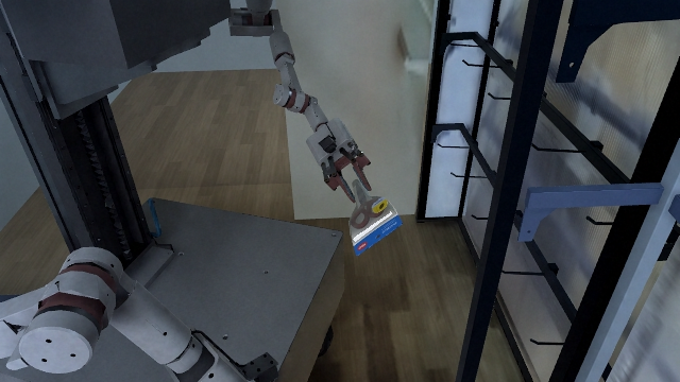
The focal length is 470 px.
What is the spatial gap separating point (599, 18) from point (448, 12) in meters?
1.075

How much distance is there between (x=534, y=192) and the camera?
1.615 feet

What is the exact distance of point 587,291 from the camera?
2.110ft

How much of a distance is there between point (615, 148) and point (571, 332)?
39.0 cm

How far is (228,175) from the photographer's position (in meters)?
2.153

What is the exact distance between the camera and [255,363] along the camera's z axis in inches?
20.24

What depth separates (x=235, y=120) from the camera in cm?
263.5

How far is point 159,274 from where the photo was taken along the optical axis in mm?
1053

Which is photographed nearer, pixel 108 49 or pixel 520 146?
pixel 520 146

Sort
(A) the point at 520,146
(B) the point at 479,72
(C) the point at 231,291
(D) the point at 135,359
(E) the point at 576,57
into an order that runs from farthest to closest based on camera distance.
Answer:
(B) the point at 479,72 → (C) the point at 231,291 → (D) the point at 135,359 → (A) the point at 520,146 → (E) the point at 576,57

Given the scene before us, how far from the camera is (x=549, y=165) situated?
1.140 meters

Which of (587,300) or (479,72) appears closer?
(587,300)

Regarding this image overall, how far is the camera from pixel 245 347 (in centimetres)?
88.7

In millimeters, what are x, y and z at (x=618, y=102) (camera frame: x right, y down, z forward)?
(513, -163, 867)

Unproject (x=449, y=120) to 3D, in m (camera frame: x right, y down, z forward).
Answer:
(0.375, -0.241, 1.606)

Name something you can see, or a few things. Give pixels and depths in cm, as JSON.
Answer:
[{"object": "display rack", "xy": [542, 34], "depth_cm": 39.5}]

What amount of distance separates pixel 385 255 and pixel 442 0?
0.859 meters

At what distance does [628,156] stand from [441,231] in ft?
3.221
